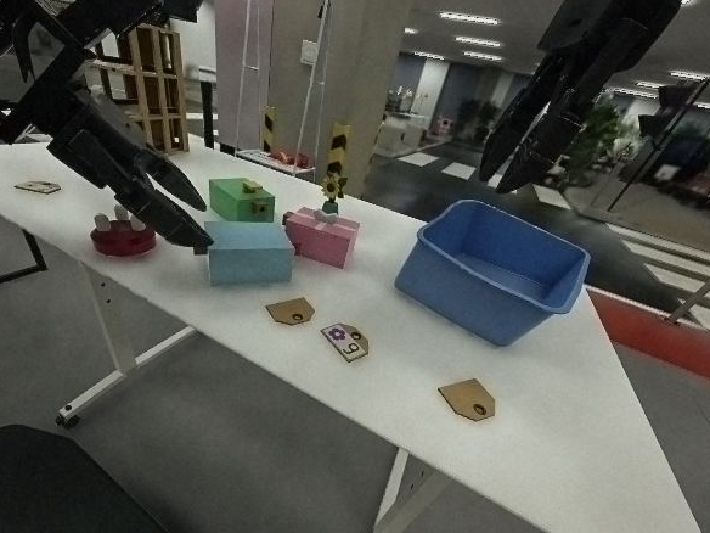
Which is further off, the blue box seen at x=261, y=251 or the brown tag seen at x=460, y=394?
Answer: The blue box
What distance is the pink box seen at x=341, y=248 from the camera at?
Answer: ~46.0 centimetres
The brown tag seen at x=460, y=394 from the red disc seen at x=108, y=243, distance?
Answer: ~45.0 centimetres
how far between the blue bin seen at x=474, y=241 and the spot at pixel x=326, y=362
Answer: ~42.8 centimetres
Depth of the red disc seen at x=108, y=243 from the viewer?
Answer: ~34.9 centimetres
